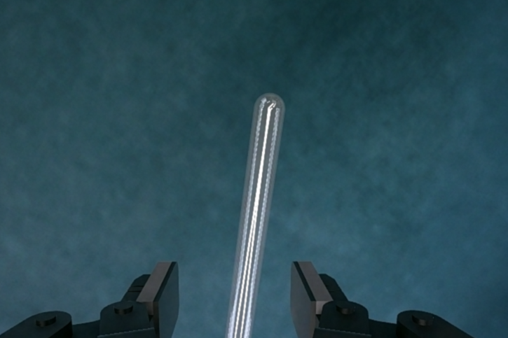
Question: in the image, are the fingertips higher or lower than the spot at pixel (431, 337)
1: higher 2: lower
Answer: 1

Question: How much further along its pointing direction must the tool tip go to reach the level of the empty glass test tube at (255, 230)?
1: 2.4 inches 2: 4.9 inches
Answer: 2

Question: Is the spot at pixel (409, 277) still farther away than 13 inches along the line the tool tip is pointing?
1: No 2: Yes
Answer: 1

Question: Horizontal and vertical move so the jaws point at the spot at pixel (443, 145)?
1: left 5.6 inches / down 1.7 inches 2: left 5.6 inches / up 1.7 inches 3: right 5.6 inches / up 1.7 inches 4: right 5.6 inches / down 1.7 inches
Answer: 3

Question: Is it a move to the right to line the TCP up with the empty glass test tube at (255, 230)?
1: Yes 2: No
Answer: 1

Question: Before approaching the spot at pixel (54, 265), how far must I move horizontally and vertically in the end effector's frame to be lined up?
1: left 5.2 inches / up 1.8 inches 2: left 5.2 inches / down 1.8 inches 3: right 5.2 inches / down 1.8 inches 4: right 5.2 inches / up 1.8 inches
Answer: 2

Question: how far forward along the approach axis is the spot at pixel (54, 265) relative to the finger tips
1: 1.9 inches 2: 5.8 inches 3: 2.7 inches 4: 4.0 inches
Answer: 2

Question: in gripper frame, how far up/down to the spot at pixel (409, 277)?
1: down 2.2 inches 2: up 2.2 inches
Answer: 1

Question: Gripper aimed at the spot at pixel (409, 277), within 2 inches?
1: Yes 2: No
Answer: 2

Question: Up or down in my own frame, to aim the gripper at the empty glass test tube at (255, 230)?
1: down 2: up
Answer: 1

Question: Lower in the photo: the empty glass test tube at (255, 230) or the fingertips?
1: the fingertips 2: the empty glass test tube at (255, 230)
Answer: 1

